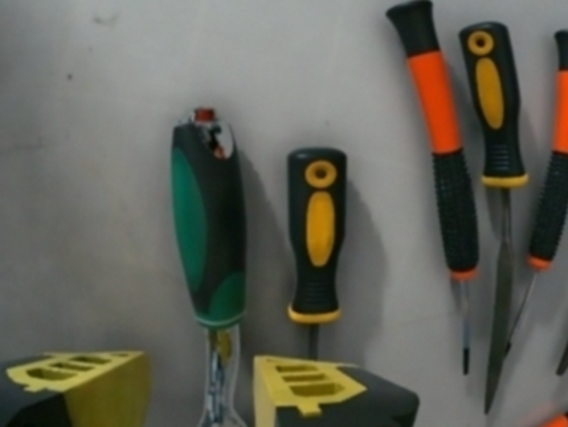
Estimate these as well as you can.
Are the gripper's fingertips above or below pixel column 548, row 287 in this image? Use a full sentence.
In the image, the gripper's fingertips are below pixel column 548, row 287.
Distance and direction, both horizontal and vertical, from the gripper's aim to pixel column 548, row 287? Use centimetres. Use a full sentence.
To center pixel column 548, row 287 on the tool axis, the gripper moves 15.4 cm to the right and 1.6 cm up.
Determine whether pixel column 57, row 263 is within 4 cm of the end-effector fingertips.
no
